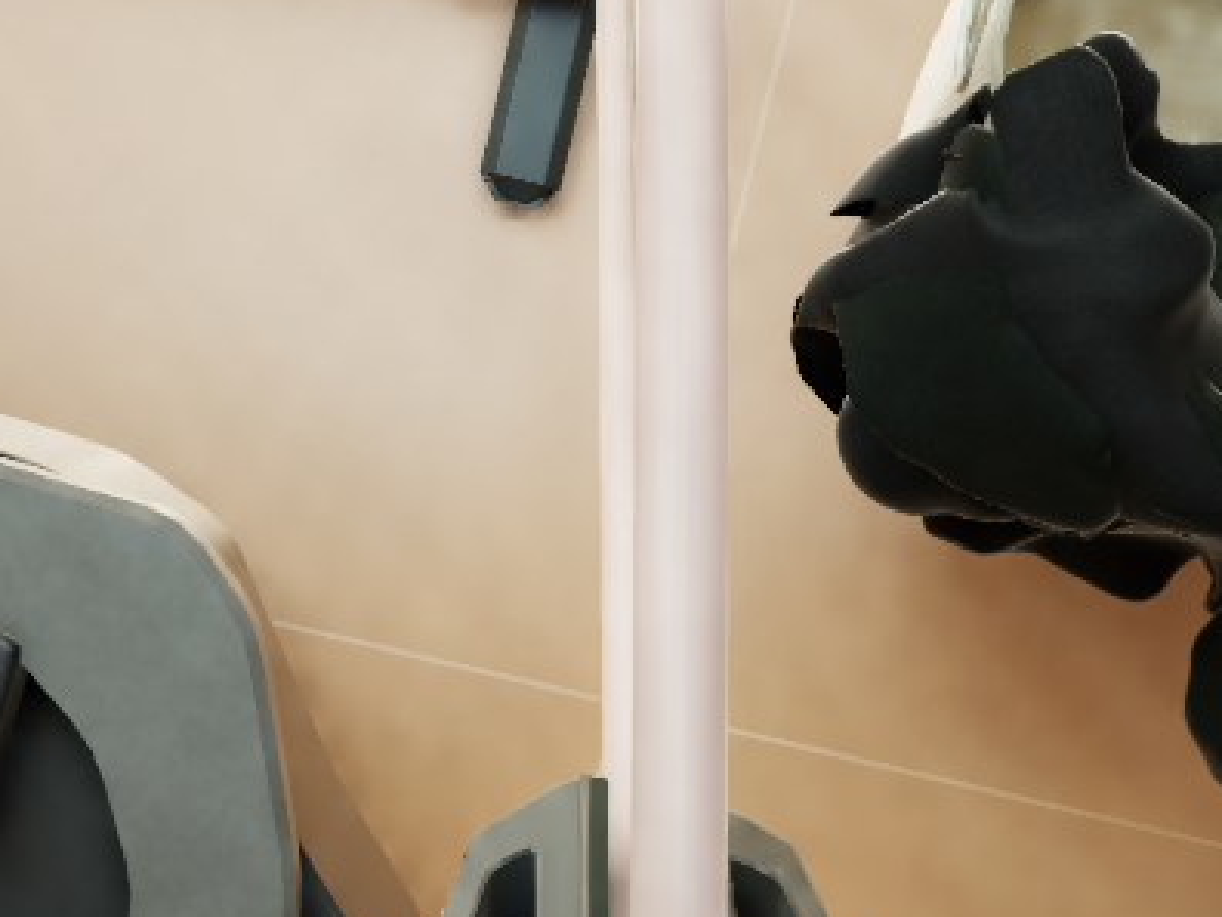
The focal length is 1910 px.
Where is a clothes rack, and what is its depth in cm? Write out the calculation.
Position in the image: (560, 69)
Opposite edges: (499, 80), (583, 92)
Apparent size = √((583 − 499)² + (92 − 80)²) = 85 px
Actual size ≈ 4.2 cm
Depth = focal length × actual size / apparent size = 1910 × 4.2 / 85 = 94.4 cm
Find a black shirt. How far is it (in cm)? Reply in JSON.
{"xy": [1087, 288], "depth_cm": 64.1}
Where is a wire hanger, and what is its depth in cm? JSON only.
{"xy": [677, 825], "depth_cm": 7.2}
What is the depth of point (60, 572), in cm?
71.5
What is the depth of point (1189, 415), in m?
0.669
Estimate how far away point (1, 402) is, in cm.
98.2
